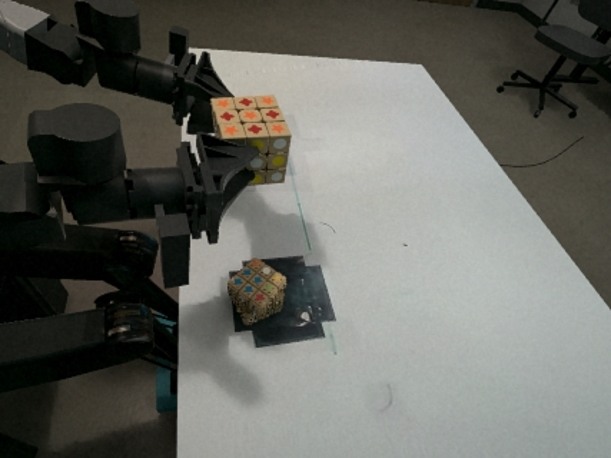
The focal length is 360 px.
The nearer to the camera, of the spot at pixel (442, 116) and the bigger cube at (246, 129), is the bigger cube at (246, 129).
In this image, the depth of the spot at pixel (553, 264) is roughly 71 cm.
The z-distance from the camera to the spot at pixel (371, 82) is 107 cm.
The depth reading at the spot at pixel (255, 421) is 46 cm.
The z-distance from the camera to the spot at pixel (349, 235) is 68 cm.
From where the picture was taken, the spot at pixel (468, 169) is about 87 cm away.
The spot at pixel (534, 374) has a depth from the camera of 55 cm.
